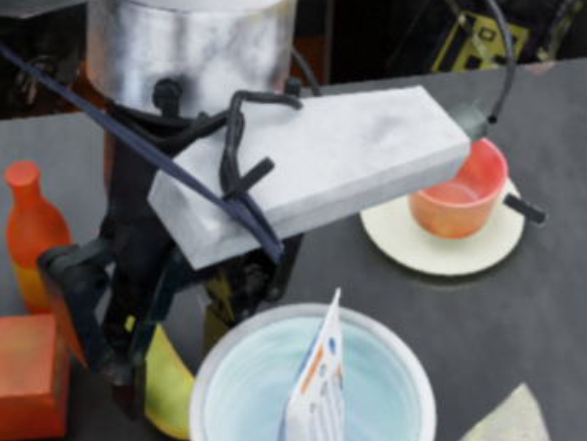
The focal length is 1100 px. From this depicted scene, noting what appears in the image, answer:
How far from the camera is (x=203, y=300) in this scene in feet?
2.048

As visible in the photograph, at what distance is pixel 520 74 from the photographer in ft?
2.426

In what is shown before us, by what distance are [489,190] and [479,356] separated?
105mm

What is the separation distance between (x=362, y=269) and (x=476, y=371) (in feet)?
0.289

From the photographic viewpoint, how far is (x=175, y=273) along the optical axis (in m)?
0.504

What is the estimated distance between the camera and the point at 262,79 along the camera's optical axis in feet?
1.459

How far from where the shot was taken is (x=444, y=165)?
0.452 m

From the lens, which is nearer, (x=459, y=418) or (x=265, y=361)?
(x=265, y=361)

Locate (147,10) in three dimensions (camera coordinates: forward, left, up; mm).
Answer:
(416, 56, 80)

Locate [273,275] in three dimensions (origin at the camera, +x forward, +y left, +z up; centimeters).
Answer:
(55.8, 1.0, -2.8)

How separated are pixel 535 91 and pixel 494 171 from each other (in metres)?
0.113

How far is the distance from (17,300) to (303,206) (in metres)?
0.272

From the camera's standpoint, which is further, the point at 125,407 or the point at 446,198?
the point at 446,198

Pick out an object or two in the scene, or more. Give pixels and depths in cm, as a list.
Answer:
- orange-red cube [33, 390]: 53.4 cm

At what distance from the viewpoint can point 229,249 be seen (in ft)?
1.307

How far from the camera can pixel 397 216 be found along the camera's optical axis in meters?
0.660

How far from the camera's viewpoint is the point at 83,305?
48.3cm
